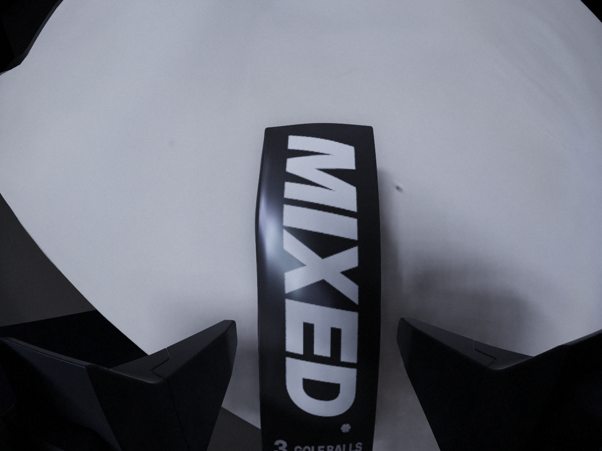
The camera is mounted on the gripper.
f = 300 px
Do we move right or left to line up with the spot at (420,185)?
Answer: right
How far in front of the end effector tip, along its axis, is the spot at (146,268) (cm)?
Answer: 3
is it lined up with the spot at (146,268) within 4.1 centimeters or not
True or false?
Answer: false
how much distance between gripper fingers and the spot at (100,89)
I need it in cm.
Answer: 19
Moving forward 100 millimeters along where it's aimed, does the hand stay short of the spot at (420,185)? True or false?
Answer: false
